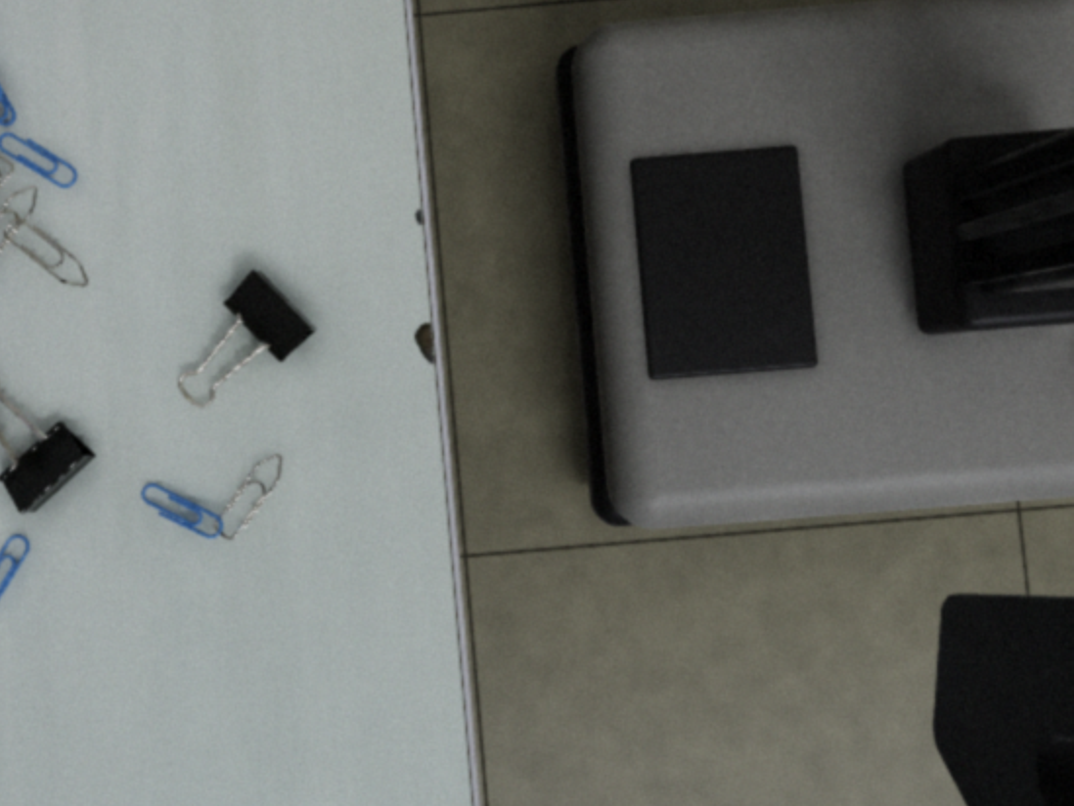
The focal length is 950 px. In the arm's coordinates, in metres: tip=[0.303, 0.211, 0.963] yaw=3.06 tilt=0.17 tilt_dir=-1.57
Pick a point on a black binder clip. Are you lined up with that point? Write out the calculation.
Black binder clip: pixel (280, 321)
Where the gripper would land: (461, 403)
Error right in the picture ≈ -0.053 m
Error up in the picture ≈ 0.044 m
Picture right, in the arm's axes = (cos(yaw), sin(yaw)) = (cos(3.06), sin(3.06)) = (-0.997, 0.082)
Picture up, in the arm's axes = (-sin(yaw), cos(yaw)) = (-0.082, -0.997)
Move = error right × picture right + error up × picture up = -0.053 × (-0.997, 0.082) + 0.044 × (-0.082, -0.997) = (0.049, -0.048) m
Goal = tip + move = (0.303, 0.211) + (0.049, -0.048) = (0.352, 0.163) m
Distance to move = √(0.049² + (-0.048)²) = 0.069 m
Lined up (within 0.02 m)? 0.069 ≥ 0.02, so no
